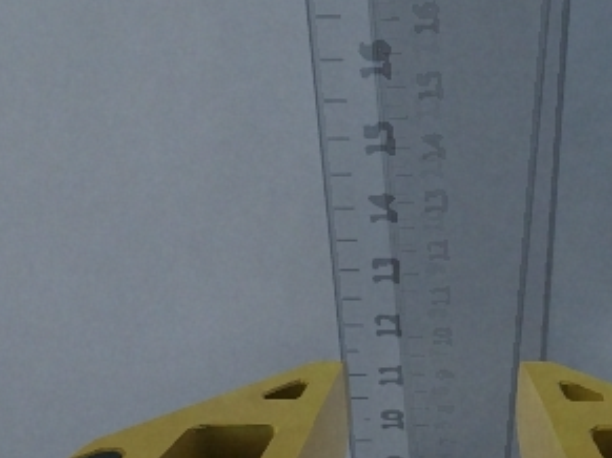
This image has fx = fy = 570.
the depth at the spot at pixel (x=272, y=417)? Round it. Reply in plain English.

The distance from the camera to the spot at pixel (x=272, y=417) is 8 cm.

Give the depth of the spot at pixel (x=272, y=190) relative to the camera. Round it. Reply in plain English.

Looking through the camera, the spot at pixel (x=272, y=190) is about 10 cm away.

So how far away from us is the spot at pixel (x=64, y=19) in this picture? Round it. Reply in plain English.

The range from the camera to the spot at pixel (x=64, y=19) is 9 cm.

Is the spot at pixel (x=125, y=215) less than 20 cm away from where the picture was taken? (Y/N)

Y

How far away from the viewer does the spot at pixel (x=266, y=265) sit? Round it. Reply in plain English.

In this image, the depth of the spot at pixel (x=266, y=265) is roughly 11 cm.

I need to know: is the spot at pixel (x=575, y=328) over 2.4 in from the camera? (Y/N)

Y

